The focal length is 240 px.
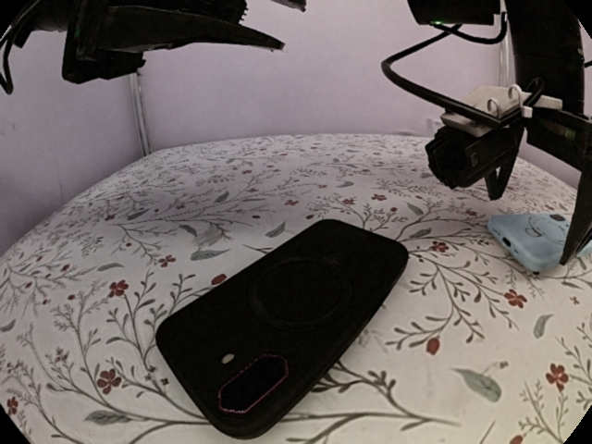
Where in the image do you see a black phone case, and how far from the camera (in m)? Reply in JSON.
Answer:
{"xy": [301, 295], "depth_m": 0.118}

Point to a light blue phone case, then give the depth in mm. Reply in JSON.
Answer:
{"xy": [533, 230], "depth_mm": 144}

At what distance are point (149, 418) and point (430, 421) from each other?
0.393 ft

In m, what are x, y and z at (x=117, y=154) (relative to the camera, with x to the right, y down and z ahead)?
(-0.528, -0.201, 0.550)

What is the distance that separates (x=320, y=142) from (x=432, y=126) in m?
0.397

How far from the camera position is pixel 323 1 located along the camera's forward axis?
1.489 ft

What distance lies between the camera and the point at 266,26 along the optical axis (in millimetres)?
500

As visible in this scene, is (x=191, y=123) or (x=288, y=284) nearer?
(x=288, y=284)

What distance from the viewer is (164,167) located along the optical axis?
43.3 centimetres

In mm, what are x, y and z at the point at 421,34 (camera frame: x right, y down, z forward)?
(360, -538, 473)

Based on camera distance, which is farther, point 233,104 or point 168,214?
point 233,104

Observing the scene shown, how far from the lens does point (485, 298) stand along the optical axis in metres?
0.113

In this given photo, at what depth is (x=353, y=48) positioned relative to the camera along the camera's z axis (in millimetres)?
523

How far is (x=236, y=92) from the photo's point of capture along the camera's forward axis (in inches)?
23.71

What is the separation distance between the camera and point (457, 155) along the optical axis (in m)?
0.101

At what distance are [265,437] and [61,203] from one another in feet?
2.031

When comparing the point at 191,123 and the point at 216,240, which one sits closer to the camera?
the point at 216,240

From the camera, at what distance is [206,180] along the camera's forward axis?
0.328 m

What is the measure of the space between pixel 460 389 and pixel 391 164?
337 mm
